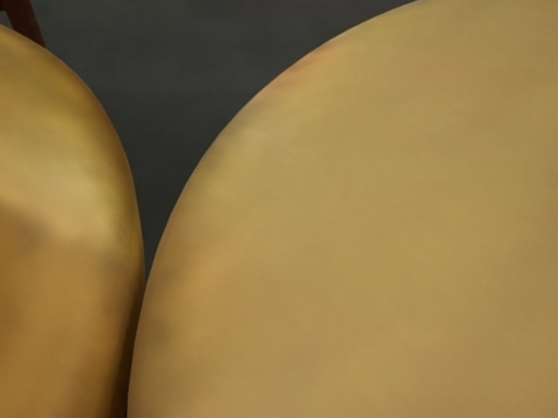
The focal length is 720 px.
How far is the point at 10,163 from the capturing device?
0.165m

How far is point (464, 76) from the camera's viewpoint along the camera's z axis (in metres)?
0.189

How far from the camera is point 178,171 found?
1.332 m

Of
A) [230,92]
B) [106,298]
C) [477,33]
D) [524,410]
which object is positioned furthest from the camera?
[230,92]

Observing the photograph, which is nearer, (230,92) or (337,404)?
(337,404)

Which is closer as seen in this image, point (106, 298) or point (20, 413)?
point (20, 413)

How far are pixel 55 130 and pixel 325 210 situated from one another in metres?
0.075

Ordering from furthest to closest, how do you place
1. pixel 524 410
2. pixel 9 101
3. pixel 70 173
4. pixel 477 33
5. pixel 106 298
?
pixel 477 33, pixel 9 101, pixel 70 173, pixel 106 298, pixel 524 410

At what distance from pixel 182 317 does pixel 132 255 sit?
2.9cm

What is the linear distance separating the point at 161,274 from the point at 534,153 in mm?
86

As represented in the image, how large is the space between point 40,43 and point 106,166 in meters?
1.185

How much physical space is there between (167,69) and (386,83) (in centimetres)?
152.2

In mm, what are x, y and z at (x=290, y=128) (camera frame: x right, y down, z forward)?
(3, -19, 170)

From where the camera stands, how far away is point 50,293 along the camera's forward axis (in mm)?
132

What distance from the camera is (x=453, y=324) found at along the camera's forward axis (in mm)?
122

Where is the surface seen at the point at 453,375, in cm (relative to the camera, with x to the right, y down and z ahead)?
(2.7, 2.6, 11.4)

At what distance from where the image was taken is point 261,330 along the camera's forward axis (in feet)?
0.397

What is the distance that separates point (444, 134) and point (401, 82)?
0.085ft

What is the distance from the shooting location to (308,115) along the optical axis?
17.4cm

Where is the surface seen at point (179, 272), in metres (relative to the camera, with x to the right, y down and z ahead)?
(-0.018, 0.012, 0.132)

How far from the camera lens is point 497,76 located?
7.42 inches

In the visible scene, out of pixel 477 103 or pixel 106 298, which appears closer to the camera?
pixel 106 298

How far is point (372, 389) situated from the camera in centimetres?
11.2
